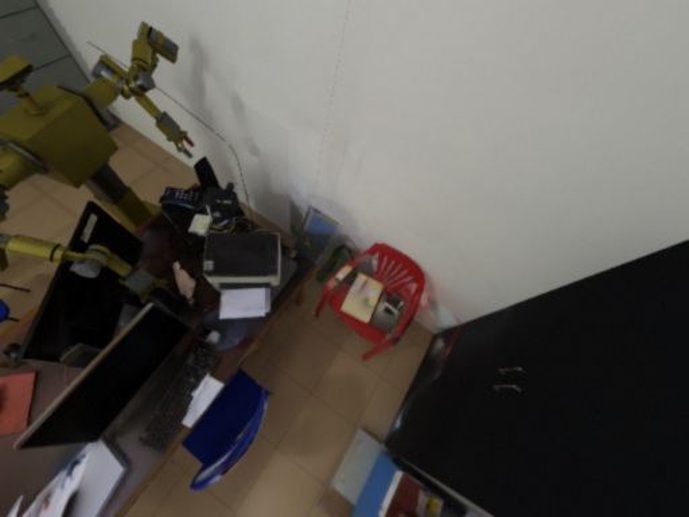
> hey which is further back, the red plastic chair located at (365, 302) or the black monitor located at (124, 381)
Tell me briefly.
The red plastic chair.
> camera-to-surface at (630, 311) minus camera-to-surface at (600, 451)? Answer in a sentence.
The gap is 16.7 centimeters.
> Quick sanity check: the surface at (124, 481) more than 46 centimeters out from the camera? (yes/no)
Yes.
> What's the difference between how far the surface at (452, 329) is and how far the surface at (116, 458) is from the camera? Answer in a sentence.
Depth difference is 98.3 centimeters.
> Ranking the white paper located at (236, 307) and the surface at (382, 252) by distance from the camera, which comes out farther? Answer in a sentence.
I'd go with the surface at (382, 252).
